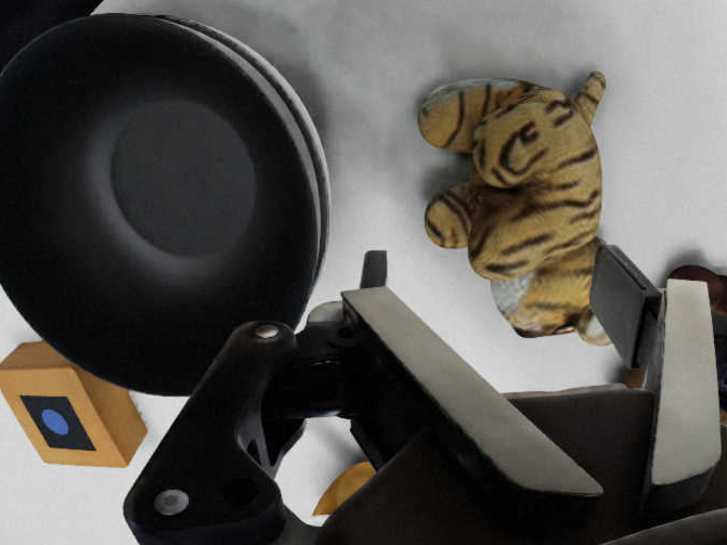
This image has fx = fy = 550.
Is the black bowl at (125, 213) located more distant from the camera compared to the tiger at (552, 223)?
Yes.
What's the distance to the spot at (427, 3) from the camera position?
Around 24.6 centimeters.
what's the real distance the black bowl at (125, 213) to the tiger at (552, 223)
Around 22.0 centimeters.
How far away from the viewer does the spot at (650, 424) sit?
Around 8.7 centimeters.
